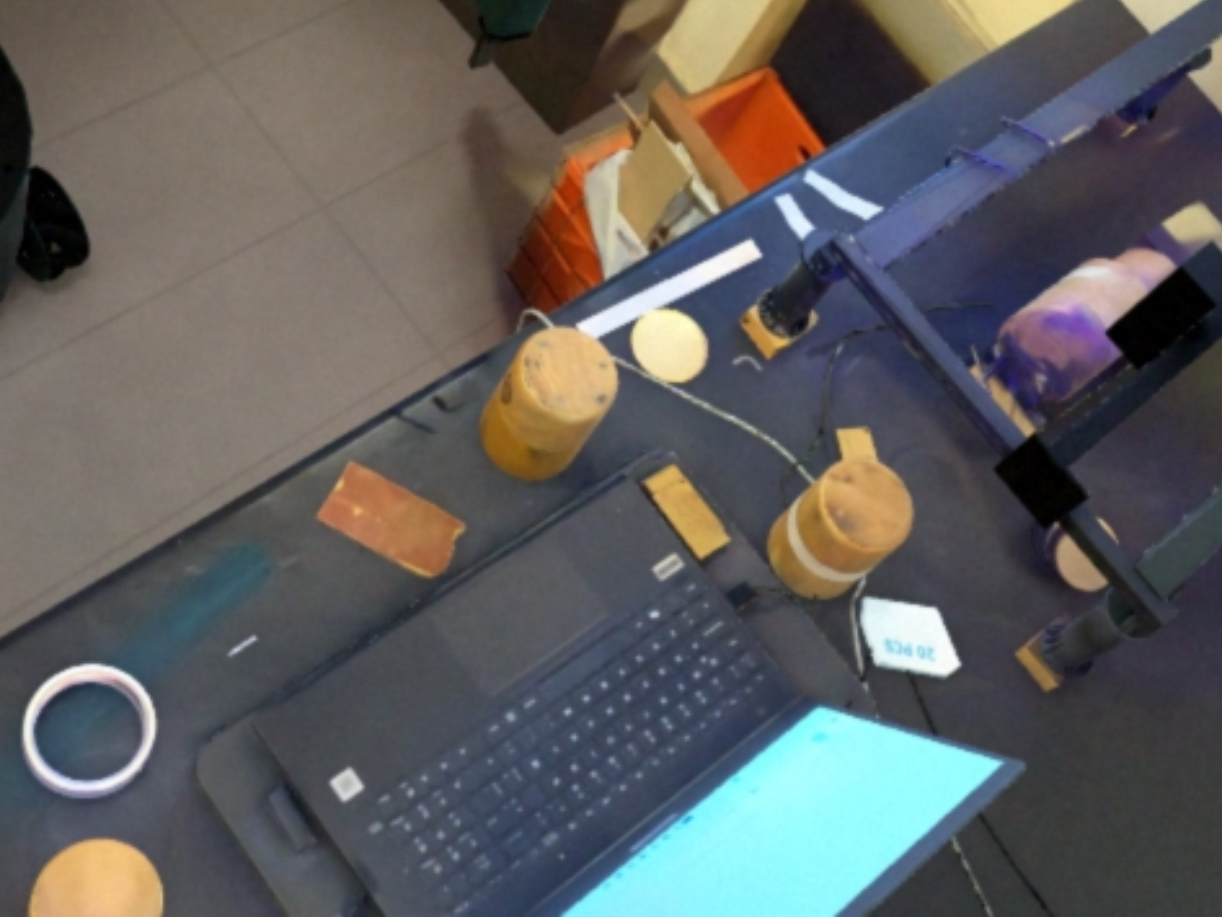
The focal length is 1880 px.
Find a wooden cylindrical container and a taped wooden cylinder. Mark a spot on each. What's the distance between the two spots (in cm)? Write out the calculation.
Wooden cylindrical container: pixel (494, 430), depth ≈ 155.8 cm
Taped wooden cylinder: pixel (864, 492), depth ≈ 154.7 cm
Offset in the image plane ≈ 30.8 cm
Depth offset = 155.8 - 154.7 = 1.1 cm
Total distance = √(offset in the image plane² + depth offset²) = √(30.8² + 1.1²) = 30.8 cm
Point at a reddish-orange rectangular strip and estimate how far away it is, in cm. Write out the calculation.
Location: (391, 530)
Opposite edges: (334, 488), (452, 556)
Apparent size = √((452 - 334)² + (556 - 488)²) = 136 px
Real size ≈ 11.0 cm
Depth = focal length · real size / apparent size = 1880 · 11.0 / 136 = 152.1 cm
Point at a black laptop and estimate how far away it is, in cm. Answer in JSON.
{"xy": [461, 750], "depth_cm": 142.9}
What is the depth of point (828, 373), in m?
1.722
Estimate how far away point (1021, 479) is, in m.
1.516
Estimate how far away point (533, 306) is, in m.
2.596
